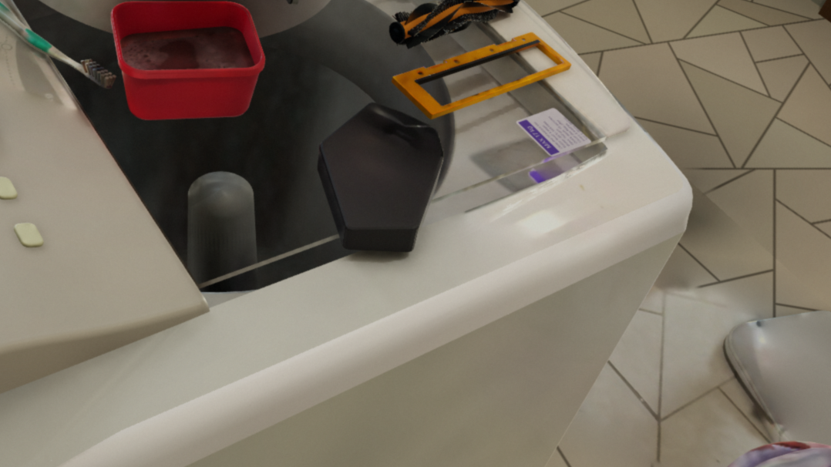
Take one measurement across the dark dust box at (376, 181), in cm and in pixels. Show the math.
Actual size: about 9.9 cm
Opposite edges: (317, 160), (430, 200)
Size in pixels = sqrt((430 - 317)^2 + (200 - 160)^2) = 120 px
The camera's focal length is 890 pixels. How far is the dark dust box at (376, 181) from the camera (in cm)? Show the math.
Depth = focal length * actual size / size in pixels = 890 * 9.9 / 120 = 73.4 cm
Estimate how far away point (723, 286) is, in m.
1.935
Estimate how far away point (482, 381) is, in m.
0.838
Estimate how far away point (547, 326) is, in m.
0.831
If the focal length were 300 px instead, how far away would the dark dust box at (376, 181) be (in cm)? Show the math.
Depth = focal length * actual size / size in pixels = 300 * 9.9 / 120 = 24.8 cm
